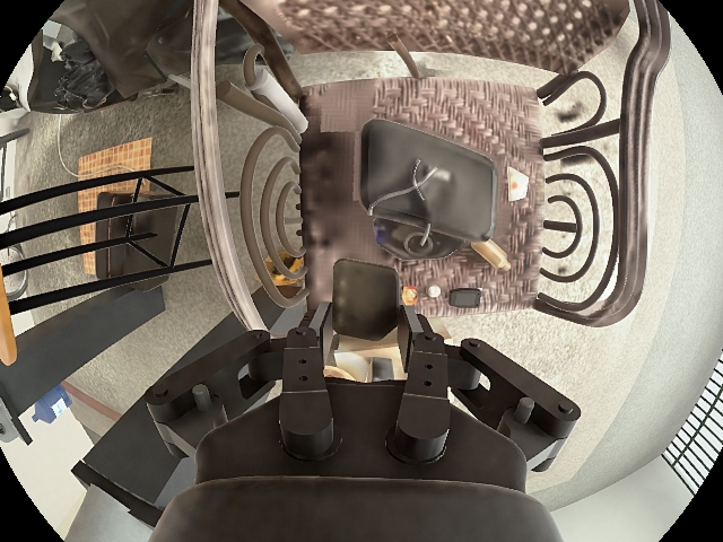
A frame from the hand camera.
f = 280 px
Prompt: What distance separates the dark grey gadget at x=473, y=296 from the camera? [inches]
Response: About 19.9 inches.

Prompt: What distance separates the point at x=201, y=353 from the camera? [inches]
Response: About 18.4 inches.

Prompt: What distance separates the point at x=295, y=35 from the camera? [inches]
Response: About 10.3 inches.

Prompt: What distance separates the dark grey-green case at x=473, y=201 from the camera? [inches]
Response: About 15.7 inches.

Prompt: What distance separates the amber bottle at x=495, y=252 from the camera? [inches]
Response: About 18.3 inches.

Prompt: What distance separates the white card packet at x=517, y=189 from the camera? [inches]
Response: About 18.0 inches.

